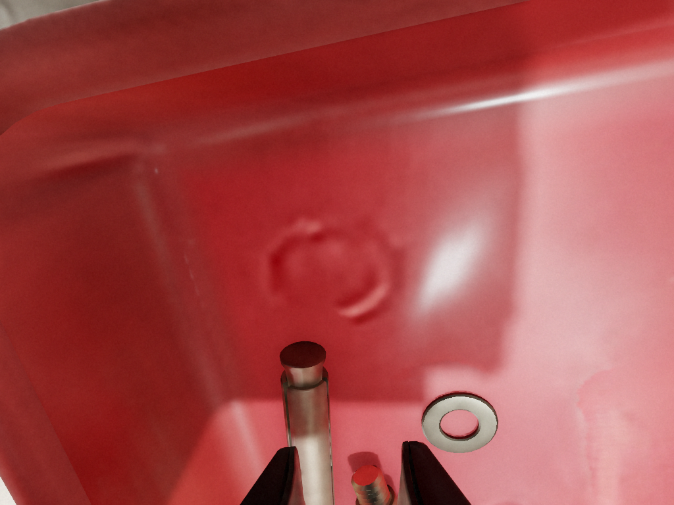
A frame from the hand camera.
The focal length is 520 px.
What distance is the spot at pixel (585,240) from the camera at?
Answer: 98 mm
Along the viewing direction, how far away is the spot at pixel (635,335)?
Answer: 105 mm
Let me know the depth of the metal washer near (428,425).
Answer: 117 mm
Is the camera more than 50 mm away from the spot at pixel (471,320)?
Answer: yep
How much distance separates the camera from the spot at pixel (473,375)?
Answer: 112 mm
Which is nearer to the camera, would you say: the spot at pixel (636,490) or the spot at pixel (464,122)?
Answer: the spot at pixel (464,122)
